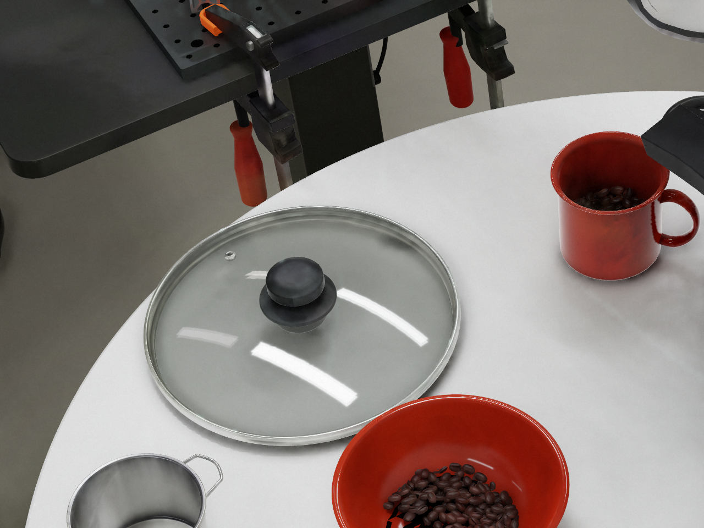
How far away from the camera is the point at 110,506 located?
4.625 ft

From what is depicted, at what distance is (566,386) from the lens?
1.482 meters

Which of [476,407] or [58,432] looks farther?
[58,432]

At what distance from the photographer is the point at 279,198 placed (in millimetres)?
1658

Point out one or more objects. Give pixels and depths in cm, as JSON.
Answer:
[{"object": "red mug", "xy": [609, 248], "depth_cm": 152.5}, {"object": "loose coffee beans", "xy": [421, 493], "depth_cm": 140.9}]

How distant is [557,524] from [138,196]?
1560 millimetres

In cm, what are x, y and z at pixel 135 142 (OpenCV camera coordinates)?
(-31.4, -17.6, 287.8)

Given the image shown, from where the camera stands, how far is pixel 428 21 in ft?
9.857

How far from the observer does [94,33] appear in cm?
172.4

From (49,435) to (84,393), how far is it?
0.998 m

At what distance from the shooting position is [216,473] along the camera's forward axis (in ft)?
4.782

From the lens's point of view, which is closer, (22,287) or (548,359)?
(548,359)

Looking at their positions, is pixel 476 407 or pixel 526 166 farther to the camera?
pixel 526 166

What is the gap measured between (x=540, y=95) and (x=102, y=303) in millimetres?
703

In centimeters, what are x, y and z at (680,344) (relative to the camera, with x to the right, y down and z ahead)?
(24.8, 6.0, 150.1)

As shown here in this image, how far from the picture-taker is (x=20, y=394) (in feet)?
8.383

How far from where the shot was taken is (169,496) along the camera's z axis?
141.5 centimetres

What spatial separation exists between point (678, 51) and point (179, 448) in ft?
5.269
